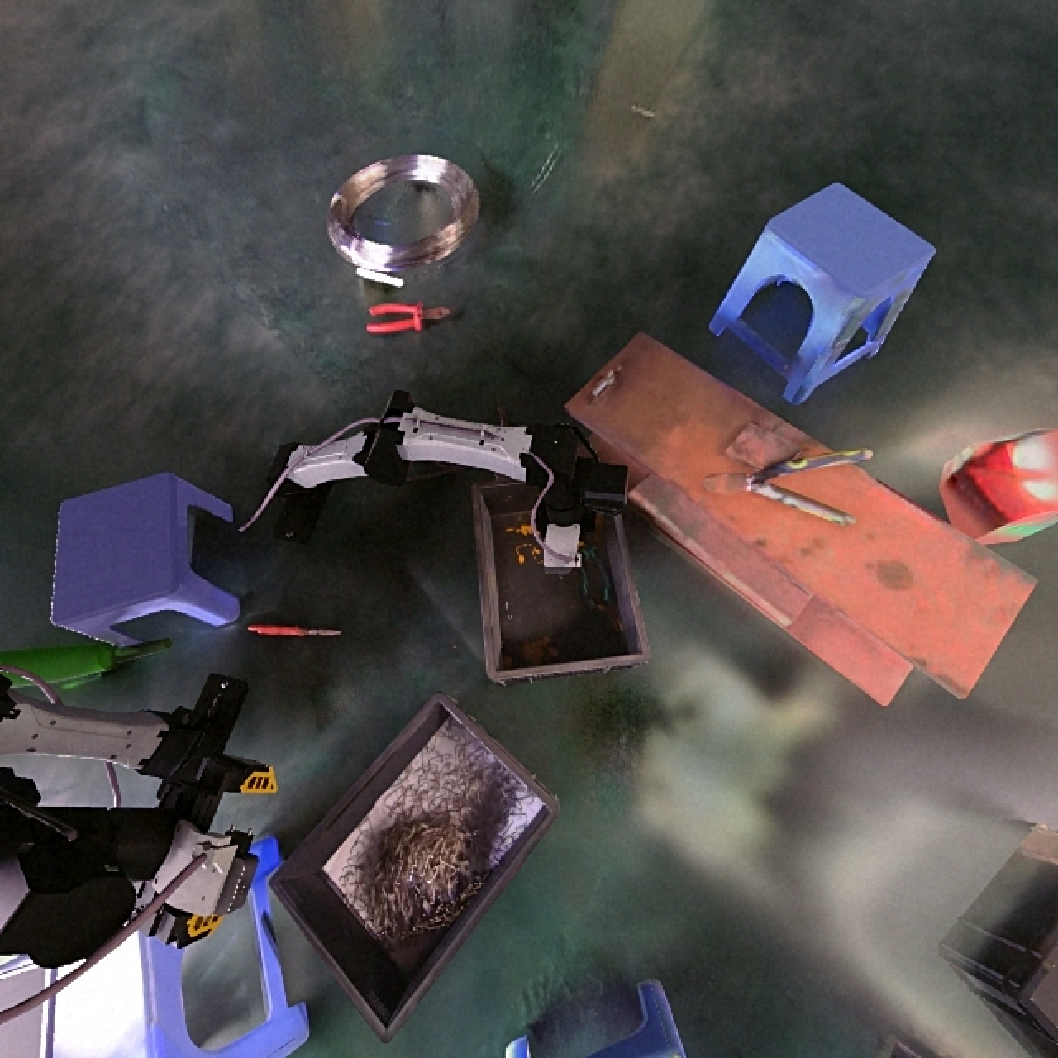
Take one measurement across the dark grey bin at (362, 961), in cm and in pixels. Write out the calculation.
Actual size ≈ 24.4 cm
Edges: (339, 800), (477, 923)
Size in the image = √((477 − 339)² + (923 − 800)²) = 185 px
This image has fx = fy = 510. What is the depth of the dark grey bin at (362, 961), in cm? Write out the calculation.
Depth = focal length × actual size ÷ size in the image = 510 × 24.4 ÷ 185 = 67.3 cm
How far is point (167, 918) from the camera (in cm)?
45.3
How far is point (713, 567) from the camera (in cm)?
91.1
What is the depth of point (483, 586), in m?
0.811
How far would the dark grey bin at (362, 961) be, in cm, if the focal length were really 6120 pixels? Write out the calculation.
Depth = focal length × actual size ÷ size in the image = 6120 × 24.4 ÷ 185 = 807.2 cm
